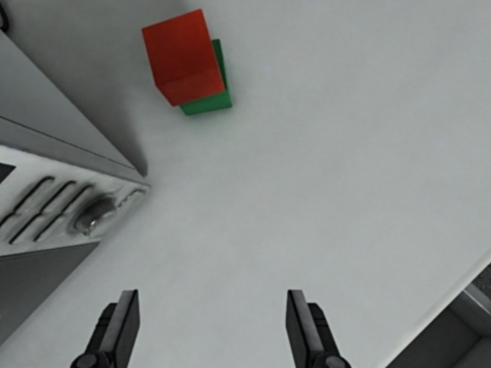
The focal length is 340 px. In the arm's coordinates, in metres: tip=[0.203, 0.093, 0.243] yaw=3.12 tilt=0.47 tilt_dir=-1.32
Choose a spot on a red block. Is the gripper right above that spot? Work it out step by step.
Red block: pixel (180, 37)
Spot straight below the gripper: (237, 257)
Gap right in the image ≈ -0.036 m
Gap up in the image ≈ 0.174 m
Image right, in the arm's axes = (cos(yaw), sin(yaw)) = (cos(3.12), sin(3.12)) = (-1.000, 0.022)
Image up, in the arm's axes = (-sin(yaw), cos(yaw)) = (-0.022, -1.000)
Move = gap right * image right + gap up * image up = -0.036 * (-1.000, 0.022) + 0.174 * (-0.022, -1.000) = (0.032, -0.175) m
Goal = tip + move = (0.203, 0.093) + (0.032, -0.175) = (0.235, -0.082) m
Length of the move = sqrt(0.032^2 + (-0.175)^2) = 0.178 m
Lined up (within 0.02 m)? 0.178 >= 0.02, so no
